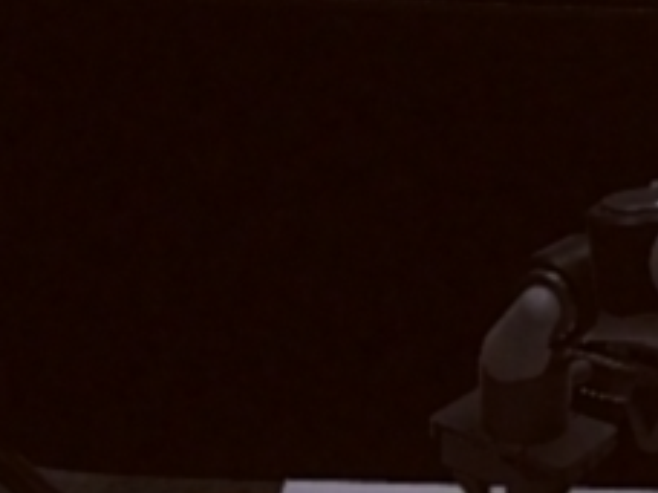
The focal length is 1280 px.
Input: What's the camera depth reading for the surface at (624, 82)?
A. 28.0 feet B. 10.4 feet C. 17.0 feet D. 6.3 feet
Output: D
Input: Could you estimate how far the surface at (304, 347) is from the camera?
A. 3.8 feet B. 2.1 feet C. 7.0 feet
Output: C
Input: Distance of the surface at (275, 246) from the lens?
A. 3.3 feet B. 6.8 feet
Output: B
Input: which is nearer, the surface at (483, 405) or the surface at (79, 379)
A. the surface at (79, 379) B. the surface at (483, 405)
Output: B
Input: Need depth of the surface at (549, 110) from the camera.
A. 2.3 feet B. 1.3 feet C. 3.8 feet D. 6.3 feet
Output: D
Input: the depth at the surface at (79, 188)?
A. 3.4 feet B. 6.9 feet C. 0.8 feet D. 1.6 feet
Output: B
Input: What's the 3D distance the surface at (483, 405) to the surface at (304, 347)?
A. 4.5 feet B. 1.2 feet C. 2.3 feet D. 0.6 feet
Output: A
Input: Compute the norm of the vector from the surface at (79, 188) to the surface at (79, 379).
A. 0.7 feet B. 1.1 feet
Output: B
